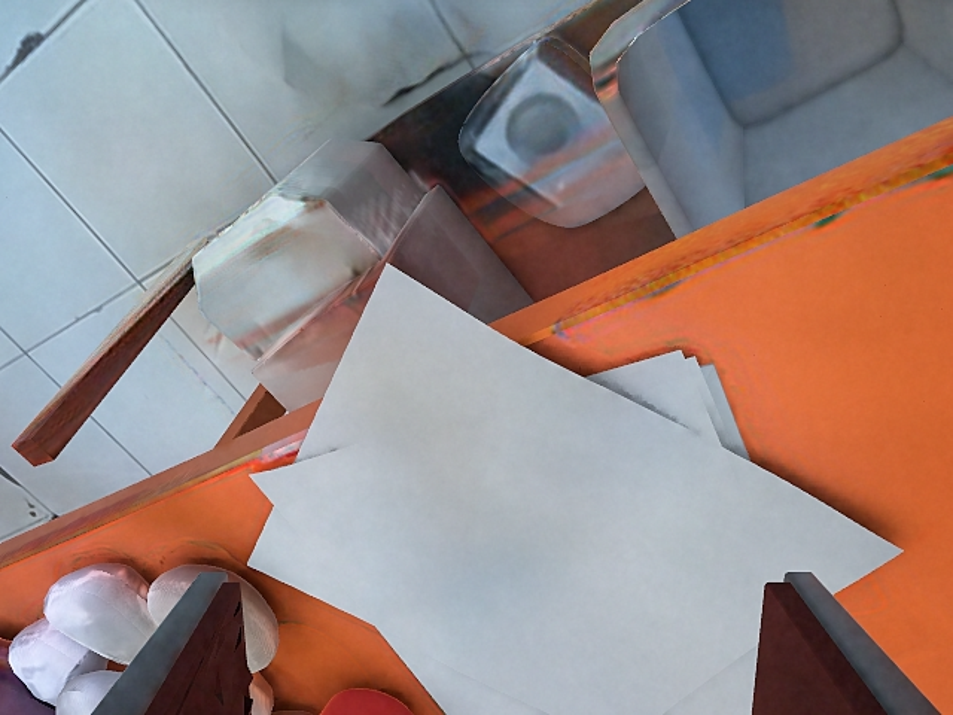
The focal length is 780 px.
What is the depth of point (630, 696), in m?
0.48
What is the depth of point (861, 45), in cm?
93.6
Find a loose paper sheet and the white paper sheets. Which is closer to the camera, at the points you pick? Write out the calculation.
Loose paper sheet: pixel (633, 389), depth ≈ 35.2 cm
White paper sheets: pixel (593, 617), depth ≈ 45.0 cm
Compare the depths: 35.2 < 45.0
Closer: loose paper sheet
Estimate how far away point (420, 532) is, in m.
0.44
